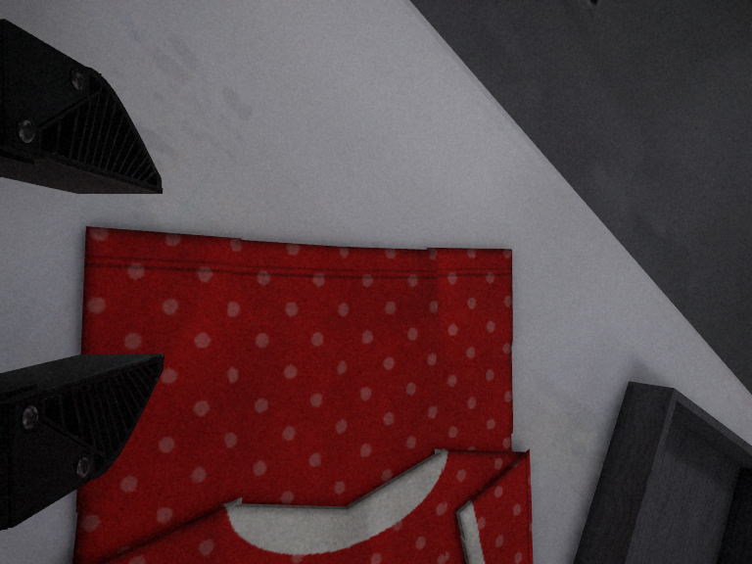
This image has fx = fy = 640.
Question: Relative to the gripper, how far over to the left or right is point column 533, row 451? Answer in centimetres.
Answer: right 17.2

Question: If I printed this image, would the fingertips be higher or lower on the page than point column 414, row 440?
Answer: higher

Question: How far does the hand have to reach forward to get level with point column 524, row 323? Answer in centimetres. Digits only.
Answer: 31.1

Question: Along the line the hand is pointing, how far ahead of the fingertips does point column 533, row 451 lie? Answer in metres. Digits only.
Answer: 0.316

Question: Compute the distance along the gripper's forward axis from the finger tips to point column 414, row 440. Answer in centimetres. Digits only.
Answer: 23.7

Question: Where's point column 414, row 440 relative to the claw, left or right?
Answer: right

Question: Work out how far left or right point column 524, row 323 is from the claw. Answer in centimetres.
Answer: right 16.4

